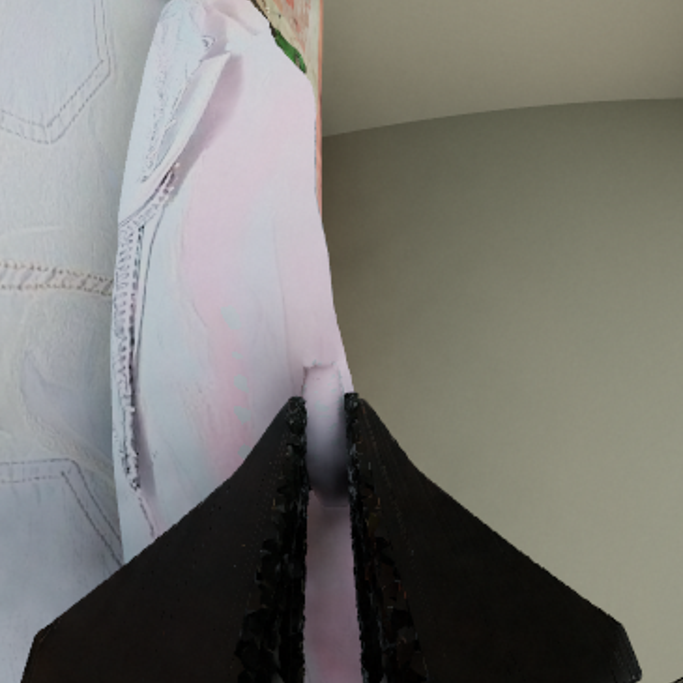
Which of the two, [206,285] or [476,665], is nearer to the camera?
[476,665]

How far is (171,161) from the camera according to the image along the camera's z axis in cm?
13.7

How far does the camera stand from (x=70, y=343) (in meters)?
0.147

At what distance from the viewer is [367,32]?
154.4 centimetres

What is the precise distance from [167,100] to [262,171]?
59 mm

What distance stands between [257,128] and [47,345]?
0.363 ft

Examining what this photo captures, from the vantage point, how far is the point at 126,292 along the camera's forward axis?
14.0 centimetres

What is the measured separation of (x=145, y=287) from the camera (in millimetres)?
138

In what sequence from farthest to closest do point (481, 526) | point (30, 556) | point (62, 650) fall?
point (30, 556), point (481, 526), point (62, 650)

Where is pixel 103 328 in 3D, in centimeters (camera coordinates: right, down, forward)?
(-9.9, -0.2, 16.4)

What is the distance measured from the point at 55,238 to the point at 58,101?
5.7cm

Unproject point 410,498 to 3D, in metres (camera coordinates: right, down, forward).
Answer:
(0.009, 0.022, 0.057)

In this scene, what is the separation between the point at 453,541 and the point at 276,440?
0.125ft

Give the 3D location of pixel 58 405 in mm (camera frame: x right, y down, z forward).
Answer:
(-107, 29, 142)

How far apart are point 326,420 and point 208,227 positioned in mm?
77

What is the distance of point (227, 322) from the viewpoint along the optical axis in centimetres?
12.8

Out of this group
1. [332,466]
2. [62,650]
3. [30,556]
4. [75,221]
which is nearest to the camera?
[62,650]

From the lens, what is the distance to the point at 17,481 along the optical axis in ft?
0.397

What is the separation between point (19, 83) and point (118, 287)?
9.0 centimetres

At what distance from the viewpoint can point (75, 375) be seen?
0.493ft

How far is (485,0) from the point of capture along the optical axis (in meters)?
1.319

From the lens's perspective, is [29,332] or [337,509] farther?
[29,332]

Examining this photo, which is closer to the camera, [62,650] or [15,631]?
[62,650]
